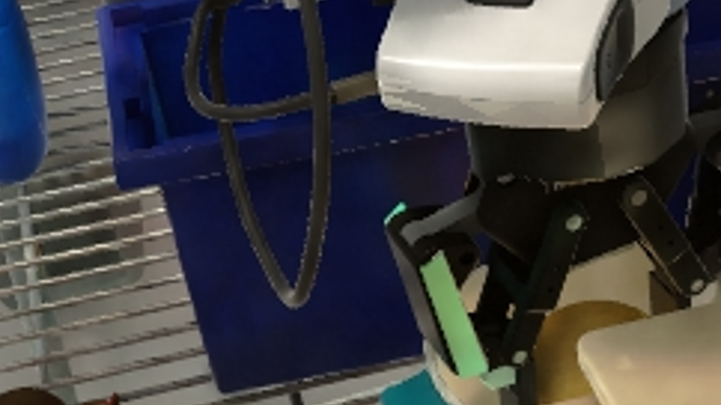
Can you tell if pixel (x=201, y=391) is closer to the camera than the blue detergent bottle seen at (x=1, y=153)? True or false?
False.
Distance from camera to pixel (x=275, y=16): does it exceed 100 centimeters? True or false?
False.
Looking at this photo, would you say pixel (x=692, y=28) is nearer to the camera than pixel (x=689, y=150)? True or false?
False.
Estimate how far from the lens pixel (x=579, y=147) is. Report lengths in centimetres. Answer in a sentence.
The depth of pixel (x=579, y=147) is 57.7 centimeters.
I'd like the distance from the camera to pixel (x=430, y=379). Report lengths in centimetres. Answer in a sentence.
Pixel (x=430, y=379) sits 66.8 centimeters from the camera.
